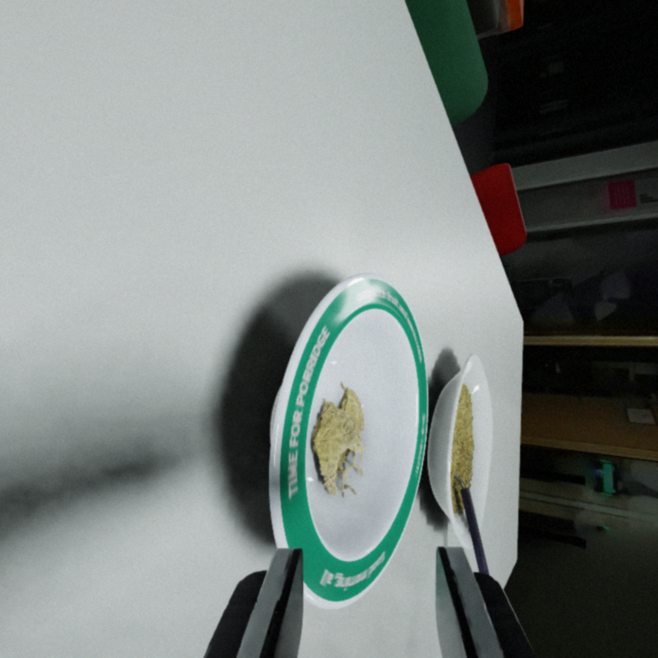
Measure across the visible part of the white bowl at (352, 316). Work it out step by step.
Physical size ≈ 15.5 cm
Edges: (345, 606), (352, 275)
Apparent size = sqrt((352 - 345)^2 + (606 - 275)^2) = 331 px
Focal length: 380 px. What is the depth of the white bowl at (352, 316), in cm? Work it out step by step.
Depth = focal length * physical size / apparent size = 380 * 15.5 / 331 = 17.8 cm
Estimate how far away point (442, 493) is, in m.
0.38
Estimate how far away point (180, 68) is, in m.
0.15
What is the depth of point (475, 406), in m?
0.53
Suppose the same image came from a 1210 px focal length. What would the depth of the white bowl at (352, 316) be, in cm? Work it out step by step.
Depth = focal length * physical size / apparent size = 1210 * 15.5 / 331 = 56.7 cm
